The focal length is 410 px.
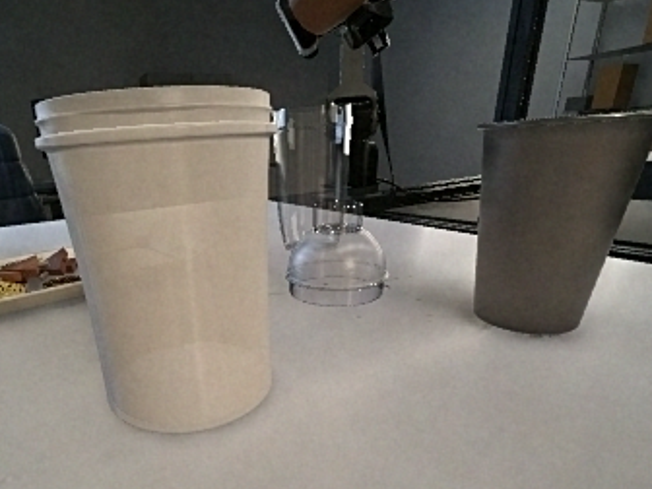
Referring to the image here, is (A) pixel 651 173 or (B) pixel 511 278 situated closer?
(B) pixel 511 278

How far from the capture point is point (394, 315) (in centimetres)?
31.6

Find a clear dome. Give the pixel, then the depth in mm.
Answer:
[340, 268], 322 mm

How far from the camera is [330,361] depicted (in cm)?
24.2

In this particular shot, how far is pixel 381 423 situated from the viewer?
18.6 cm

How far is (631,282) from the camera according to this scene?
0.396m

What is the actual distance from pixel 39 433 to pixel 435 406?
0.634 ft

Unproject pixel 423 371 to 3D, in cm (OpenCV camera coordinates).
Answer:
(5.1, 7.6, 23.6)

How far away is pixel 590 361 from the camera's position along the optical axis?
0.256 metres

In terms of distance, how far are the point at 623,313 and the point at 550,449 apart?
0.187 meters

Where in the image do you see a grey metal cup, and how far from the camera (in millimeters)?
(526,189), 268 millimeters

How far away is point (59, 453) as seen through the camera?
5.79 inches

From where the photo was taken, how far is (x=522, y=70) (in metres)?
0.677

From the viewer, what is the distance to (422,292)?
14.45 inches

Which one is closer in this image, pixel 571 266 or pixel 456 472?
pixel 456 472

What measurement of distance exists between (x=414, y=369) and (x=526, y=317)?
0.089m

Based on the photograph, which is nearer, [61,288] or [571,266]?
[571,266]

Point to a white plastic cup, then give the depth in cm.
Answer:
(162, 259), 14.7 cm

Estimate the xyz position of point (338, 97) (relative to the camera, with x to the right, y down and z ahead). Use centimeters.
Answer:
(0.2, -26.0, 87.5)

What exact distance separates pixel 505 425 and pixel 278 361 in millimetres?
118
